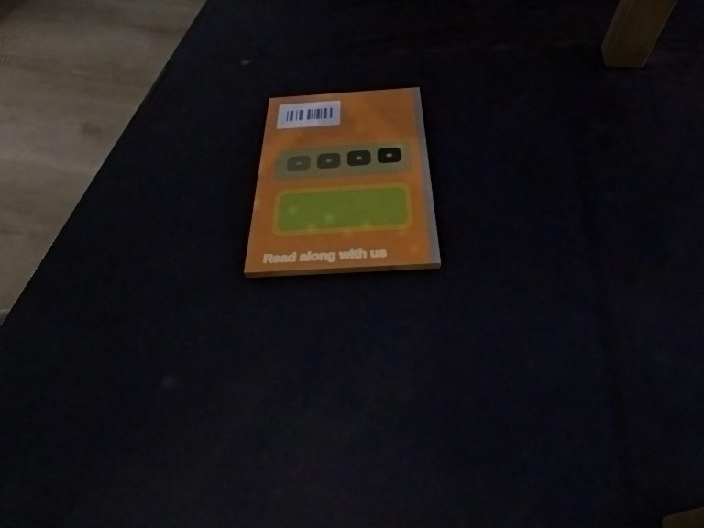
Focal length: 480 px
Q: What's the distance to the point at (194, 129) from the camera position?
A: About 44.9 cm
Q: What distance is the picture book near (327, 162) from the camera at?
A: About 40.1 cm
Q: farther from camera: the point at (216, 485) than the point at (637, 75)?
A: No
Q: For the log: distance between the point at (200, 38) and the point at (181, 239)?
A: About 28.1 cm
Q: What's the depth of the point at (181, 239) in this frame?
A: About 37.8 cm
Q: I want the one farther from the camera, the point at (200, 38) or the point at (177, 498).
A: The point at (200, 38)
